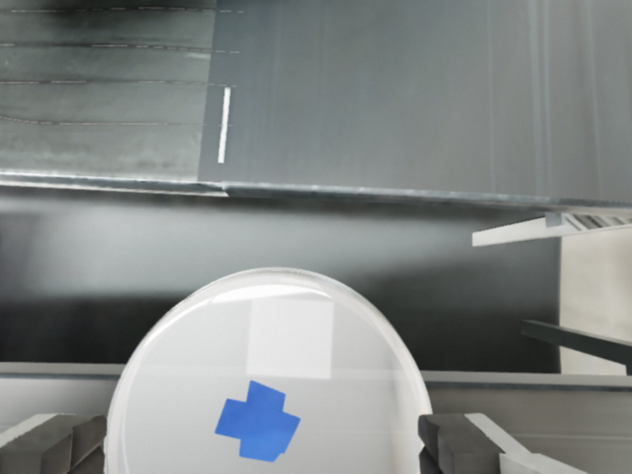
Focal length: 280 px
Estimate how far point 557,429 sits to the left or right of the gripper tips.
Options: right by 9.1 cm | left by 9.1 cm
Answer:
right by 9.1 cm
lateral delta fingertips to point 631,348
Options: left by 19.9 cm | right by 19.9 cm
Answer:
right by 19.9 cm
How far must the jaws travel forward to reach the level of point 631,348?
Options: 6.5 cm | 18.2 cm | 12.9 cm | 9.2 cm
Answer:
9.2 cm
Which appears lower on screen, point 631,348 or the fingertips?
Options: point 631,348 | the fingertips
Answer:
the fingertips
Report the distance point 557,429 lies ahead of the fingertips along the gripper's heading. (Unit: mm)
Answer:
20 mm
